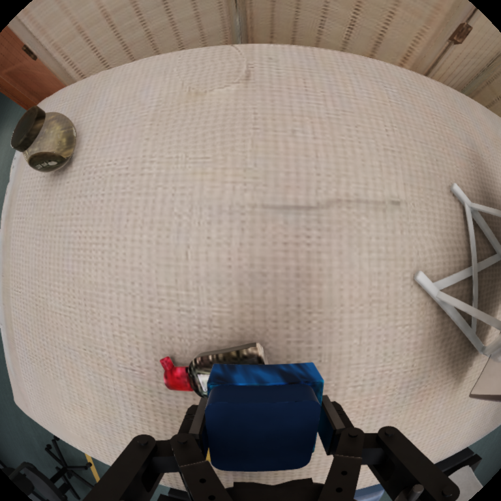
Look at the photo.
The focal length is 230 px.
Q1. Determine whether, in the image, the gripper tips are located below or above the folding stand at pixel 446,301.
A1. below

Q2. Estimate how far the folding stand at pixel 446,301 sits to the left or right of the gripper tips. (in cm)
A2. right 21.4 cm

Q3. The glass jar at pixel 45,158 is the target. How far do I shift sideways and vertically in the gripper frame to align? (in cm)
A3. left 28.2 cm, up 22.6 cm

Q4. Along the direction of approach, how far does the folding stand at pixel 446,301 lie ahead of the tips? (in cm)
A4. roughly 6.6 cm

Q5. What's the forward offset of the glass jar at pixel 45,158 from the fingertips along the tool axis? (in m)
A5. roughly 0.073 m

